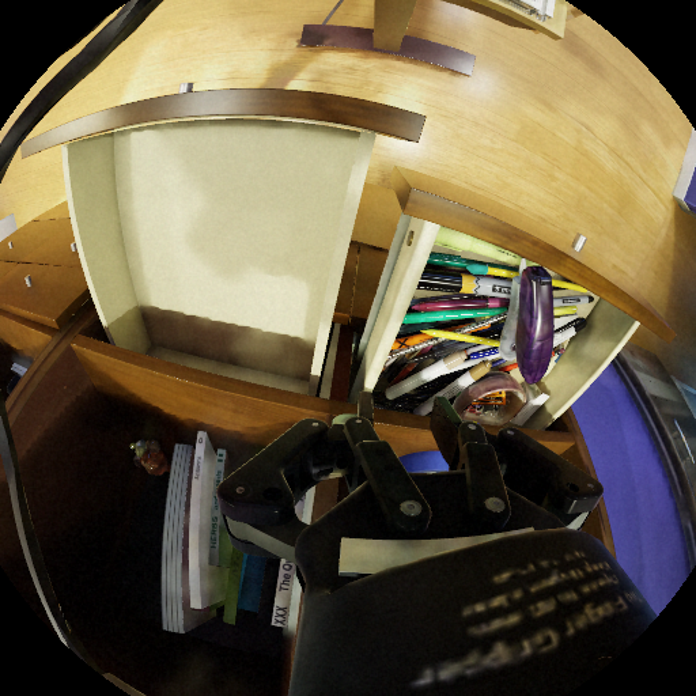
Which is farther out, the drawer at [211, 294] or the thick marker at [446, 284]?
the drawer

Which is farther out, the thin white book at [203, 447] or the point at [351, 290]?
the point at [351, 290]

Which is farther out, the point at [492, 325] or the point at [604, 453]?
the point at [604, 453]

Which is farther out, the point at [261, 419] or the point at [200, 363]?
the point at [200, 363]

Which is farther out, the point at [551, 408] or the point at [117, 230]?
the point at [551, 408]

